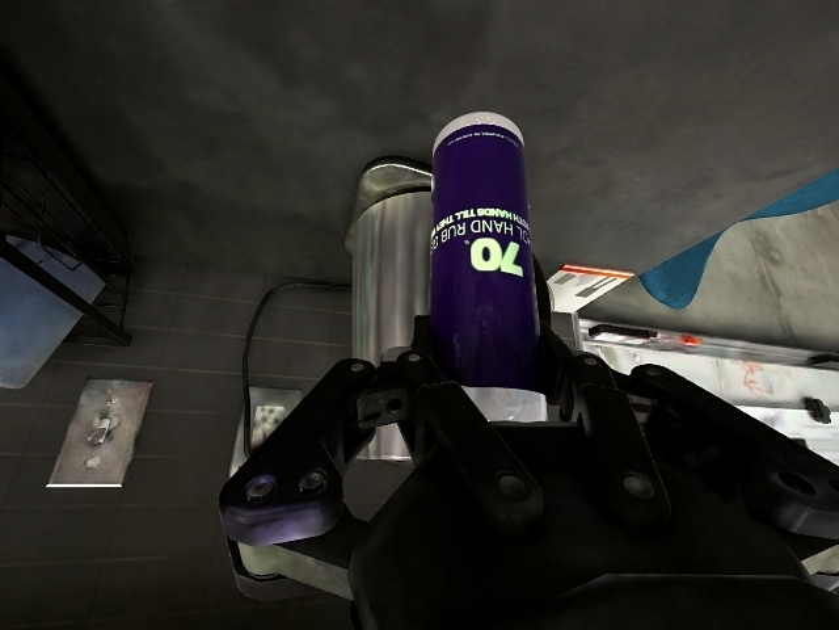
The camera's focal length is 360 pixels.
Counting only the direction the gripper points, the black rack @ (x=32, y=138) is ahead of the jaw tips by 5.3 inches.
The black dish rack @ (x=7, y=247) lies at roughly 8.6 inches from the camera.
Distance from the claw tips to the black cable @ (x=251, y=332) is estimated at 13.4 inches.
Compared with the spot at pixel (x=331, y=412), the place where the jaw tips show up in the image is higher.
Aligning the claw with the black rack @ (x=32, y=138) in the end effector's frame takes 11.3 inches left and 3.4 inches up.
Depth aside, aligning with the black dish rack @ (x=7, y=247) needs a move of 10.8 inches left and 1.0 inches up.
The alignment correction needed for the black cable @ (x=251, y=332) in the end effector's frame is 8.5 inches left and 4.5 inches down.
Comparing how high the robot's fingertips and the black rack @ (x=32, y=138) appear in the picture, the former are lower.
